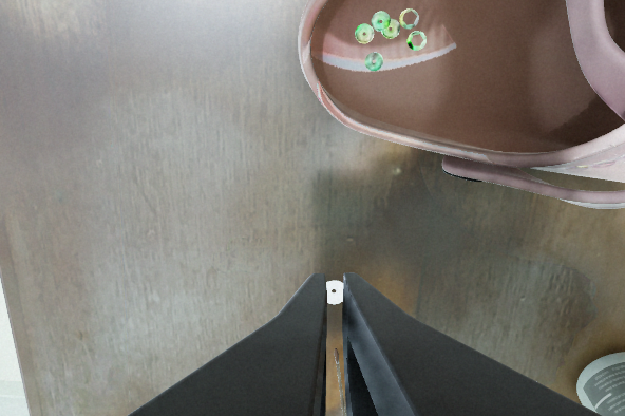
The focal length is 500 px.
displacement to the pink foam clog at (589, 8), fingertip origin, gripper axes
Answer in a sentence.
It needs 6.3 centimetres to the right, 5.9 centimetres up and 3.6 centimetres forward.
